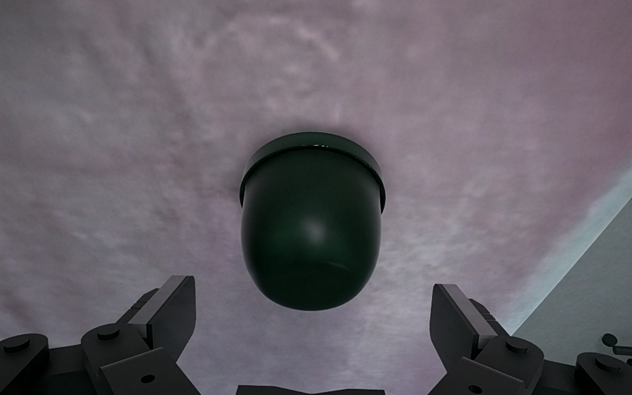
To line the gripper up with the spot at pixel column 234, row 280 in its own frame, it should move 6 cm left and 6 cm down.
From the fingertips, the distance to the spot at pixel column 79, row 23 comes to 15 cm.
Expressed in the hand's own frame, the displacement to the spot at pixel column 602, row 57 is 13 cm right, 9 cm up and 5 cm forward.
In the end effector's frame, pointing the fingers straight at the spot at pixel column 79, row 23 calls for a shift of 10 cm left and 11 cm up.
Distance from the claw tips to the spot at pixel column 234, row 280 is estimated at 17 cm.
